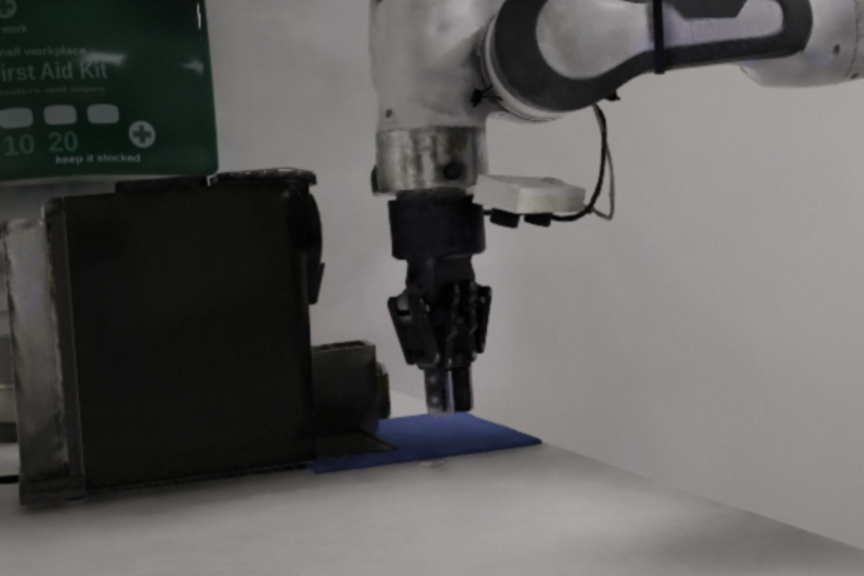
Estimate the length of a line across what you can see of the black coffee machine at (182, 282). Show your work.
Real size ~ 25.6 cm
Opposite edges: (168, 176), (209, 480)
Size in pixels = sqrt((209 - 168)**2 + (480 - 176)**2) = 307 px
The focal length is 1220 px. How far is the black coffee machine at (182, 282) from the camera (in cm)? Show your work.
Distance from the camera = focal length * real size / size in pixels = 1220 * 25.6 / 307 = 101.7 cm
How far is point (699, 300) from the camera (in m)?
2.021
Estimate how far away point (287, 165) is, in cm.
175.1
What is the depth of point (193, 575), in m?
0.708
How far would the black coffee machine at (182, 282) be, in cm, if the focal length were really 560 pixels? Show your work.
Distance from the camera = focal length * real size / size in pixels = 560 * 25.6 / 307 = 46.7 cm
